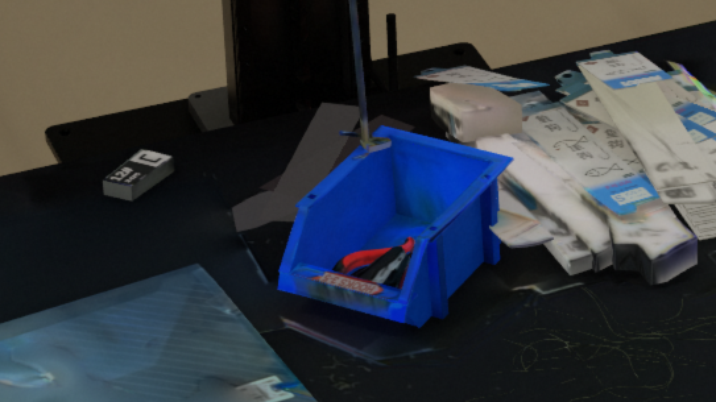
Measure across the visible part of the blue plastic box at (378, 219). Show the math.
True size: about 17.4 cm
Opposite edges: (300, 199), (499, 251)
Apparent size = sqrt((499 - 300)^2 + (251 - 199)^2) = 206 px
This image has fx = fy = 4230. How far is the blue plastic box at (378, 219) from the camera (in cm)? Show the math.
Depth = focal length * true size / apparent size = 4230 * 17.4 / 206 = 357.3 cm
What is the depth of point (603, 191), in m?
3.49
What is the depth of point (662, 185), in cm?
348.0
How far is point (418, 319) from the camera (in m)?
3.38
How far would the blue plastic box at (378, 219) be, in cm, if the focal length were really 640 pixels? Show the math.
Depth = focal length * true size / apparent size = 640 * 17.4 / 206 = 54.1 cm
